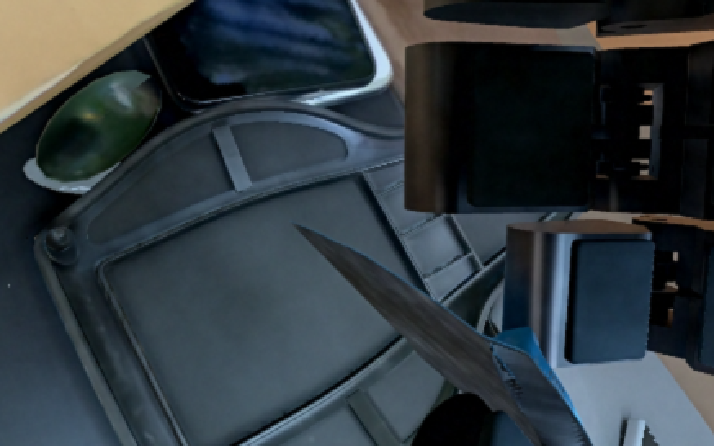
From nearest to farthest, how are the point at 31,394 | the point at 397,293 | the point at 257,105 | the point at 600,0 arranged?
1. the point at 600,0
2. the point at 397,293
3. the point at 31,394
4. the point at 257,105

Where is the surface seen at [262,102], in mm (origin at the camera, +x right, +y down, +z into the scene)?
(-46, -59, 292)

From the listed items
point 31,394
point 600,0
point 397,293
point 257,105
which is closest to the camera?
point 600,0

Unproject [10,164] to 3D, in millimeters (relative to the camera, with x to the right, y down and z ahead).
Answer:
(-146, -25, 264)

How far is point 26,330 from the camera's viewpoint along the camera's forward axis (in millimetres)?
247

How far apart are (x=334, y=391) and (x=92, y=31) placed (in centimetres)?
17.4

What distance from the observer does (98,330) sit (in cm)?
24.3

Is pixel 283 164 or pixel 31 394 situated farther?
pixel 283 164

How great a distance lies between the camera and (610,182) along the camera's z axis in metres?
0.093

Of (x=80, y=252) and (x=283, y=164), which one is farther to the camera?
(x=283, y=164)

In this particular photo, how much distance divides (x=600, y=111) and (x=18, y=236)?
9.59 inches

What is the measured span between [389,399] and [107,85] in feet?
0.626

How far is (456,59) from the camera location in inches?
3.20

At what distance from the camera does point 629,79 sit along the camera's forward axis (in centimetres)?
9.0

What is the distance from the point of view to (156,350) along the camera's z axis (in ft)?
0.838

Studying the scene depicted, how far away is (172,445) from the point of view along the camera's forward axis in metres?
0.244

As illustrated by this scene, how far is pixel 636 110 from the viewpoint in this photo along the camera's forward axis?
9.1cm

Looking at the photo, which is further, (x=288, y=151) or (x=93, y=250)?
(x=288, y=151)

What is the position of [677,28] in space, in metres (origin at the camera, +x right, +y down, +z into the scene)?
(0.053, -0.032, 0.092)

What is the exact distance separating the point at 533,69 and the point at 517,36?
1.148 feet

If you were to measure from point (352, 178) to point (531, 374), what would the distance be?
226 millimetres

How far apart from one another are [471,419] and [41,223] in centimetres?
22.3

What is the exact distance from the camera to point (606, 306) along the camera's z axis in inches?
3.99
